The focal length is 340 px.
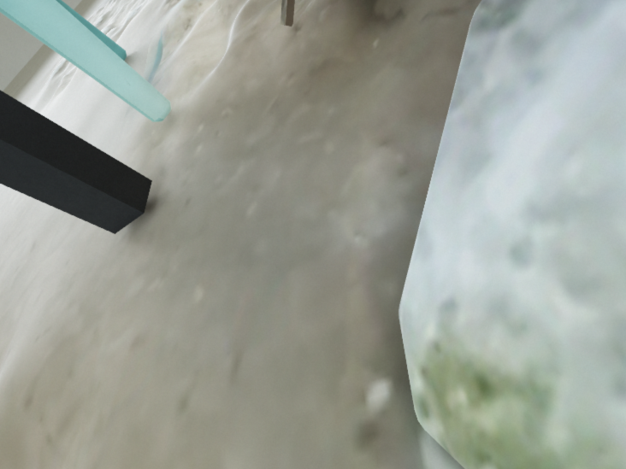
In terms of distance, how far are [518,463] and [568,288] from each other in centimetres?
4.8

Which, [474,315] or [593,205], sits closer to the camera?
[593,205]

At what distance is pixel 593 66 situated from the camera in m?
0.074

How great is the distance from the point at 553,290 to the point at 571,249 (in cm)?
1.1

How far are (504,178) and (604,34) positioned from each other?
38 mm

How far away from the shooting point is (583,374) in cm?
7.0

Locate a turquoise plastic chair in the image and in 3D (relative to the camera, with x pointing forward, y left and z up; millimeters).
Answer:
[33,9], at (375, 259, 212)

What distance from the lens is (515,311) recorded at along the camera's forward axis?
85 millimetres

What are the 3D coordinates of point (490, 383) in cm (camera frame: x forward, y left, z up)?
(9.0, -5.0, -4.2)

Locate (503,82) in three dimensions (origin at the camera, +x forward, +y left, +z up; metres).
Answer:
(0.094, -0.055, 0.044)

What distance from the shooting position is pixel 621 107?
0.068m

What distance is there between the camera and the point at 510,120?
9.1 cm

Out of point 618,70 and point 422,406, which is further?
point 422,406

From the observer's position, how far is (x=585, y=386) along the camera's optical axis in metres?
0.070

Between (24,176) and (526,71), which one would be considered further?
(24,176)

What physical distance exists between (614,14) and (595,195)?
0.135 feet

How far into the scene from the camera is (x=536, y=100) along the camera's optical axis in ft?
0.279

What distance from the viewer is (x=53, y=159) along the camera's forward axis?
0.304m
